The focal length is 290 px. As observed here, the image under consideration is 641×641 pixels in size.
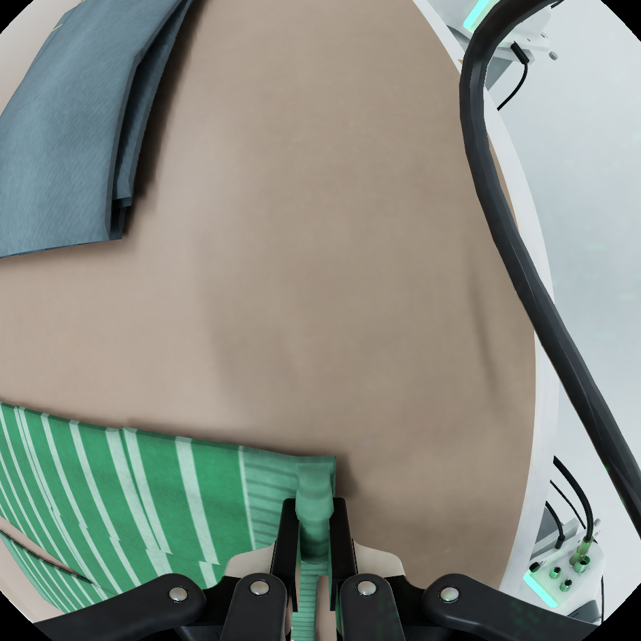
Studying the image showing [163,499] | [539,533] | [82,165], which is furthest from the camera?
[539,533]

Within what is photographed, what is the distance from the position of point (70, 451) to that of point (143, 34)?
205 mm

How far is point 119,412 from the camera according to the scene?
0.331 ft

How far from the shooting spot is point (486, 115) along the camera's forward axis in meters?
0.10

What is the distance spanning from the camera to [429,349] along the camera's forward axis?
0.332 ft

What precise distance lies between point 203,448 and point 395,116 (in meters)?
0.15

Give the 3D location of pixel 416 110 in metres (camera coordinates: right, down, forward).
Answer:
(0.041, -0.088, 0.096)

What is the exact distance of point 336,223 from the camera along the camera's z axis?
3.86 inches

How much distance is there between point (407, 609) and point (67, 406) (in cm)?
15.8

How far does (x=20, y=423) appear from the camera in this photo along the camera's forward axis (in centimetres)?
9.6

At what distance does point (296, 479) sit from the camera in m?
0.09

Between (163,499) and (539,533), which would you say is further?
(539,533)

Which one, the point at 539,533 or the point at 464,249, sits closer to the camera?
the point at 464,249

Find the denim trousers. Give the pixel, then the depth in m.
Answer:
(38,163), 0.073 m

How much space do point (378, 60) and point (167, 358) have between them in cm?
15.9

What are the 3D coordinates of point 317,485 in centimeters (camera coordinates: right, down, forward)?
(-0.1, 5.2, 8.1)

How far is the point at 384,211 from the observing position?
9.8cm

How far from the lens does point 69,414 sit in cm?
10.1
